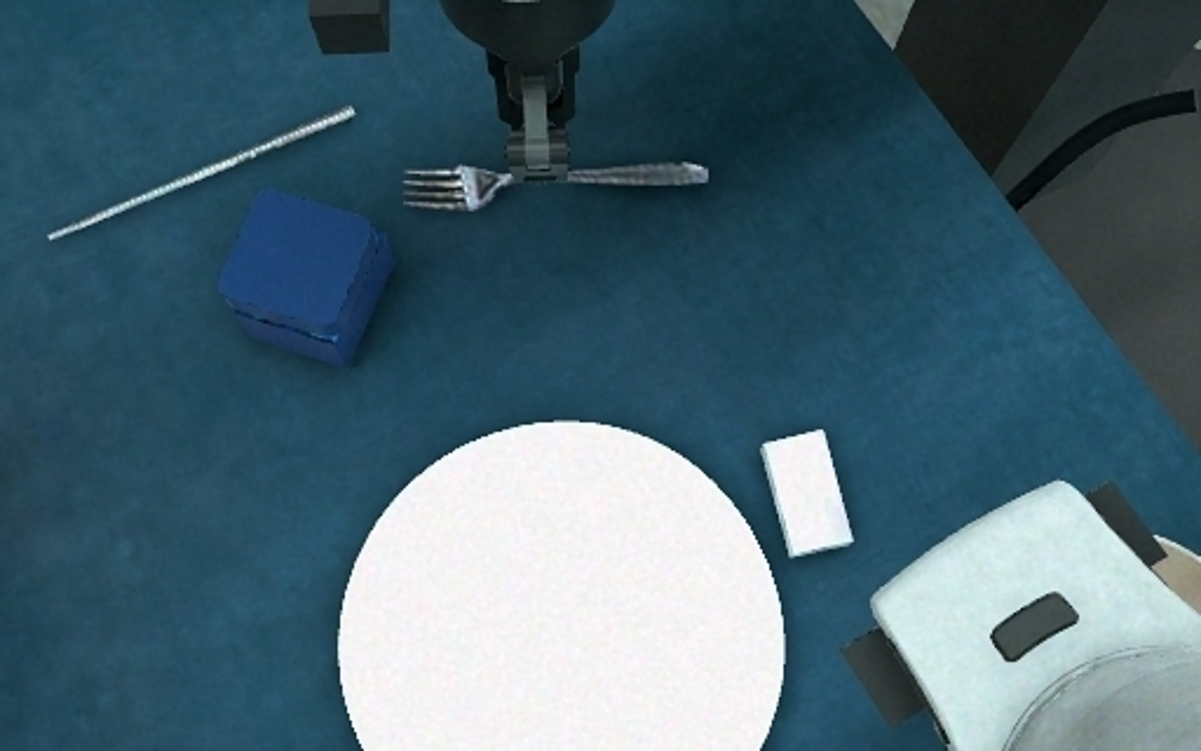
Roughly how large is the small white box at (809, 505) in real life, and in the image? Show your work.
True size ~ 5.8 cm
Endpoints: (791, 436), (821, 551)
Size in the image = sqrt((821 - 791)**2 + (551 - 436)**2) = 119 px
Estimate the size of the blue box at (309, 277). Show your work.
True size ~ 7.8 cm
Endpoints: (234, 243), (375, 307)
Size in the image = sqrt((375 - 234)**2 + (307 - 243)**2) = 155 px
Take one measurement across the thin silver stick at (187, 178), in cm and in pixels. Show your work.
True size ~ 17.4 cm
Endpoints: (49, 236), (352, 110)
Size in the image = sqrt((352 - 49)**2 + (236 - 110)**2) = 328 px
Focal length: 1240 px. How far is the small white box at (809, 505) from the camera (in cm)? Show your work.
Depth = focal length * true size / size in the image = 1240 * 5.8 / 119 = 60.4 cm
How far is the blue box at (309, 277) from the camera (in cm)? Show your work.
Depth = focal length * true size / size in the image = 1240 * 7.8 / 155 = 62.4 cm
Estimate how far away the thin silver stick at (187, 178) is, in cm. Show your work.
Depth = focal length * true size / size in the image = 1240 * 17.4 / 328 = 65.8 cm
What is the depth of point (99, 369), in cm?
64.0
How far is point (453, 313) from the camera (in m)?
0.651
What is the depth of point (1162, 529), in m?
0.618
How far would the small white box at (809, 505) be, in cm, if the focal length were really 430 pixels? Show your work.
Depth = focal length * true size / size in the image = 430 * 5.8 / 119 = 21.0 cm
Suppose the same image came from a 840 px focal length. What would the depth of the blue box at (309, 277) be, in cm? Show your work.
Depth = focal length * true size / size in the image = 840 * 7.8 / 155 = 42.3 cm
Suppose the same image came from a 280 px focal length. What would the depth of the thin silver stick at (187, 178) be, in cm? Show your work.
Depth = focal length * true size / size in the image = 280 * 17.4 / 328 = 14.9 cm
